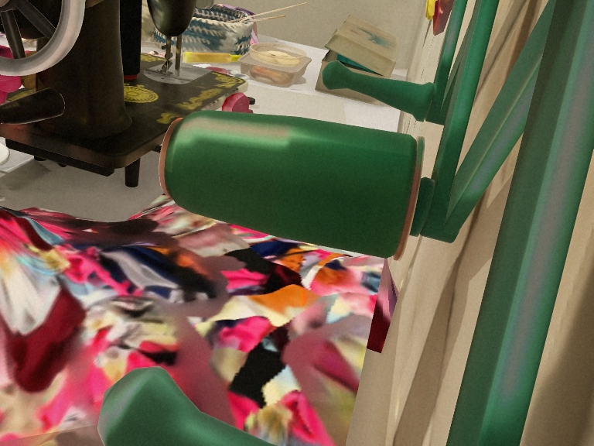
**Question:** Depth-wise, which is further back, the yellow glue stick at [225, 59] or the green peg rack at [546, 162]? Tell me briefly.
**Answer:** The yellow glue stick is deeper.

**Question:** From this vantage point, how far off is the round translucent container at [281, 56] in millimeters? Tell me briefly.
**Answer:** Looks like 1137 mm.

**Question:** How far does the translucent food container at [264, 73] lie from the point of view of this shot in millimeters? Tell me briefly.
**Answer:** It's 1073 mm away.

**Question:** the green cylinder at [247, 177] further than 120 mm from cam
**Answer:** yep

**Question:** Depth check: which is nearer the camera, the spot at pixel [29, 27] or the spot at pixel [517, 221]? Tell me briefly.
**Answer:** The spot at pixel [517, 221].

**Question:** Depth of the spot at pixel [44, 96] from the viewer in millimeters? Tell me briefly.
**Answer:** It's 481 mm away.

**Question:** Is the spot at pixel [34, 419] further away from the camera than the spot at pixel [124, 387]?
**Answer:** yep

**Question:** Measure the round translucent container at [281, 56] to the green cylinder at [247, 177], straight line. In millimeters, please. Tell me briefly.
**Answer:** Around 963 mm, point to point.

